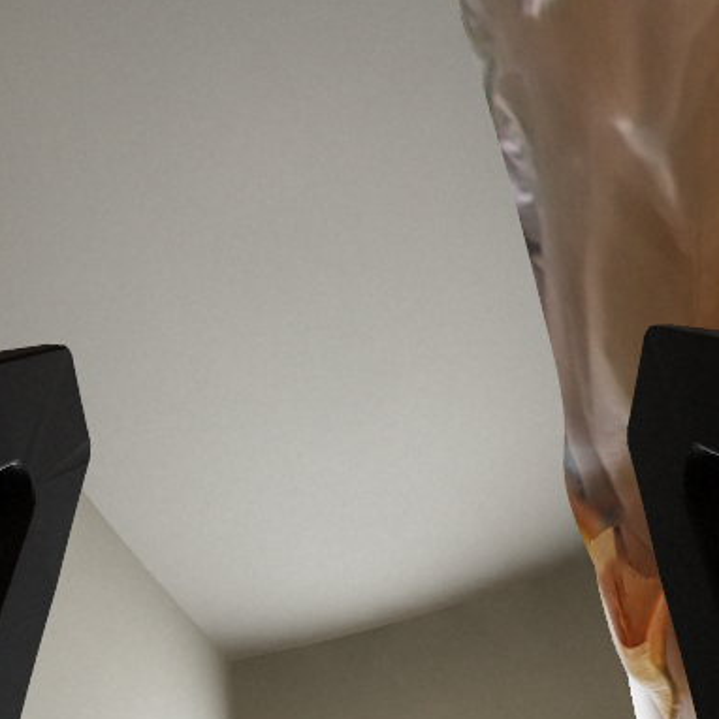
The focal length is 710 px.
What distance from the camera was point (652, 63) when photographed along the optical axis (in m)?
0.27

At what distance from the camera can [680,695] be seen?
1.524 feet

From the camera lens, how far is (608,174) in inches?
12.45

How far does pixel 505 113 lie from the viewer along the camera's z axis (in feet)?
1.13

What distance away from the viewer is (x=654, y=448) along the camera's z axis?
0.07 meters

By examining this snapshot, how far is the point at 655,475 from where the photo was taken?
2.59 inches

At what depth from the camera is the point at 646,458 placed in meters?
0.07

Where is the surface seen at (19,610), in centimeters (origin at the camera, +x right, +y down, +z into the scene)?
(-3.2, 2.5, 5.9)

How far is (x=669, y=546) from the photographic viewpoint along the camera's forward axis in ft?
0.20

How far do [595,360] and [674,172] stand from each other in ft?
0.43

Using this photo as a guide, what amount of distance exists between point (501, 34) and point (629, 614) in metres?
0.36

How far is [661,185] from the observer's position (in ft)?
0.99

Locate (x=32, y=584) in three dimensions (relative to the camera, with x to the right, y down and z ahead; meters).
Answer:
(-0.031, 0.023, 0.062)

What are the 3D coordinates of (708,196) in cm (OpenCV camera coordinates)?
(17.3, -7.6, 31.4)
